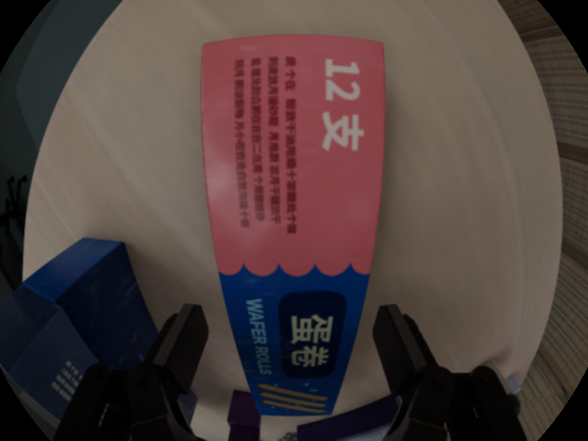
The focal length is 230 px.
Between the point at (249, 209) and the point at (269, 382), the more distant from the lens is the point at (269, 382).
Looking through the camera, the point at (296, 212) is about 0.068 m away.
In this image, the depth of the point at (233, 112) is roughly 0.057 m.
